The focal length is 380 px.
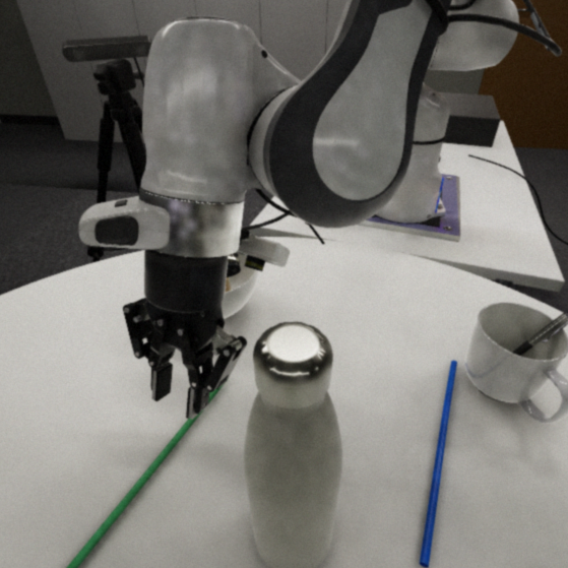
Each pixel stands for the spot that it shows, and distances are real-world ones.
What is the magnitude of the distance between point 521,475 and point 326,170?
381mm

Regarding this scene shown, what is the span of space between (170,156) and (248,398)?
0.992 feet

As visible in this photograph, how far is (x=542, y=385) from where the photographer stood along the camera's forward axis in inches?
16.39

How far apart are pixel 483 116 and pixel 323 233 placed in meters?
0.79

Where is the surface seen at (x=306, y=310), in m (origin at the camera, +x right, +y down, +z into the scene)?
(0.035, 0.041, 0.596)

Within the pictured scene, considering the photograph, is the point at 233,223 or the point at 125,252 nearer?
the point at 233,223

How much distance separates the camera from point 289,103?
0.23m

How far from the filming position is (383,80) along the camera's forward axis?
0.741 feet

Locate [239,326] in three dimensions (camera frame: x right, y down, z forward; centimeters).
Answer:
(-6.7, 6.3, 57.0)

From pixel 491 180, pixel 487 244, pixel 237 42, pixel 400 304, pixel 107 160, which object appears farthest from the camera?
pixel 491 180

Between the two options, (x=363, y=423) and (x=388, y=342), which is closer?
(x=363, y=423)

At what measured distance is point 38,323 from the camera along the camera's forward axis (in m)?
0.58

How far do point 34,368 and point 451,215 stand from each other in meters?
0.80

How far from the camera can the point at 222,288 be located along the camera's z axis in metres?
0.35

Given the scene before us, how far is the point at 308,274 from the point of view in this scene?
0.67 meters

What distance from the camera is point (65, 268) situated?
1974mm

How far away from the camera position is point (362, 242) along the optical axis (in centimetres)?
75.8
